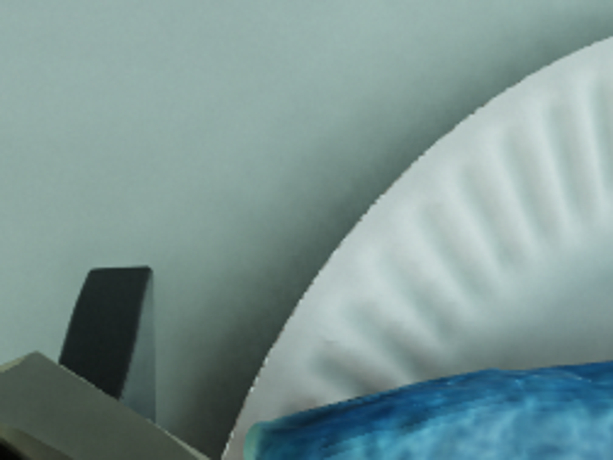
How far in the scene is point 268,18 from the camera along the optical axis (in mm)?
235

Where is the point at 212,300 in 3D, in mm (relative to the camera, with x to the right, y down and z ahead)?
(-16, 12, 234)

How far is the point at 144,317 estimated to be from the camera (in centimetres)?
14.4

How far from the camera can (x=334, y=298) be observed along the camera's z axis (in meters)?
0.230

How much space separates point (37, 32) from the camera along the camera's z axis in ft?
0.730

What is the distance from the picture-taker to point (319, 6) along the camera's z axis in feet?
0.780

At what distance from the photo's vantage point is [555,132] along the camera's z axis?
244 millimetres

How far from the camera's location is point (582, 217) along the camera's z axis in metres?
0.251

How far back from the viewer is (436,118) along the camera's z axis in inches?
9.67

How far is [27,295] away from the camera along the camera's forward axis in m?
0.224

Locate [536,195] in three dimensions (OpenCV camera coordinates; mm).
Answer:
(40, -6, 245)
